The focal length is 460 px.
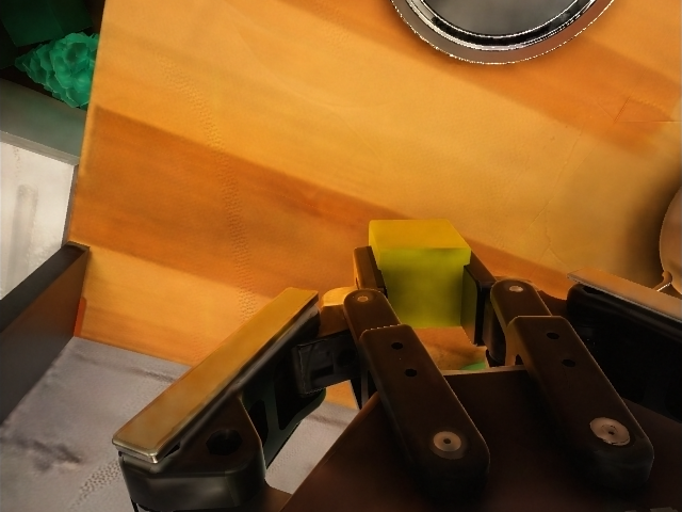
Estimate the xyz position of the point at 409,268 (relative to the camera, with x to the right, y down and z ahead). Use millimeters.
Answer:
(22, 4, 145)

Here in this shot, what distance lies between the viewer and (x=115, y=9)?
167 mm

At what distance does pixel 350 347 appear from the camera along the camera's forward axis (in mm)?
121

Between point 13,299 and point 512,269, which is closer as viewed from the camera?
point 13,299

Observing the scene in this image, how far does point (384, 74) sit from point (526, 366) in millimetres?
130

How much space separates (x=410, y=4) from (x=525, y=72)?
0.176 feet

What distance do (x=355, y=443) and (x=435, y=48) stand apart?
6.02 inches

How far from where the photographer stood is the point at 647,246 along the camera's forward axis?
0.219 meters

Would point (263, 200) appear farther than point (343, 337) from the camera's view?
Yes

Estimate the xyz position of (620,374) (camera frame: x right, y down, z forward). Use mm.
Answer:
(73, 31, 120)

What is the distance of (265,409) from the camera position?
102 millimetres

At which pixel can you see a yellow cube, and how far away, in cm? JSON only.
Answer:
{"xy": [415, 266], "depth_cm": 14.5}

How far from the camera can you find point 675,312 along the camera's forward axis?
0.335ft

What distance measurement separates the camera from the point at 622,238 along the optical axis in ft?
0.710

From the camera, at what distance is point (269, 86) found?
0.181 meters

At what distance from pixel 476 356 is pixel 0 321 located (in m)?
0.206

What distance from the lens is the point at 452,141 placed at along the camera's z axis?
7.62 inches

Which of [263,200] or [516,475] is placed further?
[263,200]
